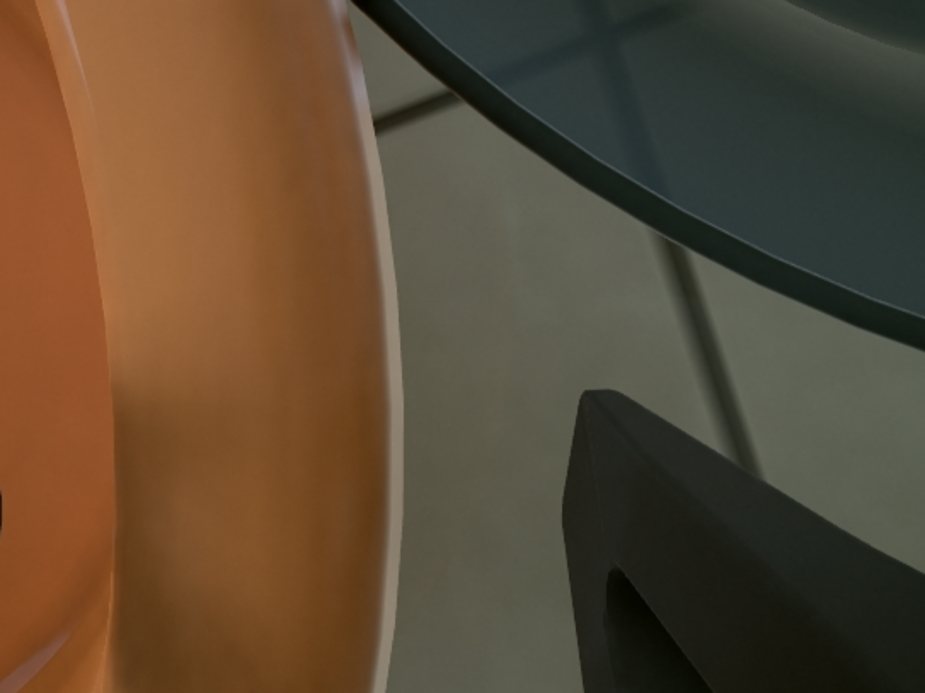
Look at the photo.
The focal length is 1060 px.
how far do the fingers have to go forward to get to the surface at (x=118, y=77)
1.1 cm

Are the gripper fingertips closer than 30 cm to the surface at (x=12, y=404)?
Yes

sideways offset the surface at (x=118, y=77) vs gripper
Left 1.2 cm

